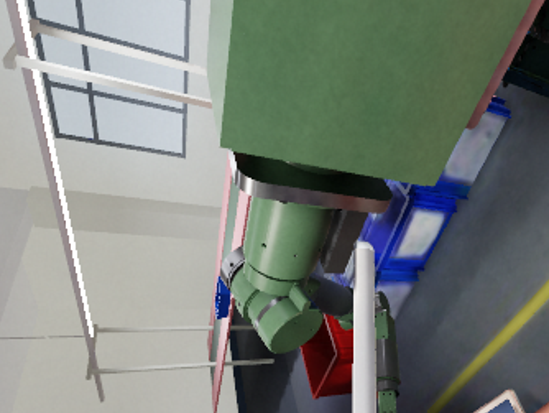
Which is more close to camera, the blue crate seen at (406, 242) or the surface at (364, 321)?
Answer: The surface at (364, 321), it seems.
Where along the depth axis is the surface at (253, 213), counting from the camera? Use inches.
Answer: Roughly 17.5in.
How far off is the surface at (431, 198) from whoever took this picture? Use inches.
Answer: 65.5in, roughly.
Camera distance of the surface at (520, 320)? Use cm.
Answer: About 120.6cm from the camera.
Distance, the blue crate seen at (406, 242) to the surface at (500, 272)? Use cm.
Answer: About 47.4cm.
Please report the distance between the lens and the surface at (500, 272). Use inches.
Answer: Its depth is about 53.1in.
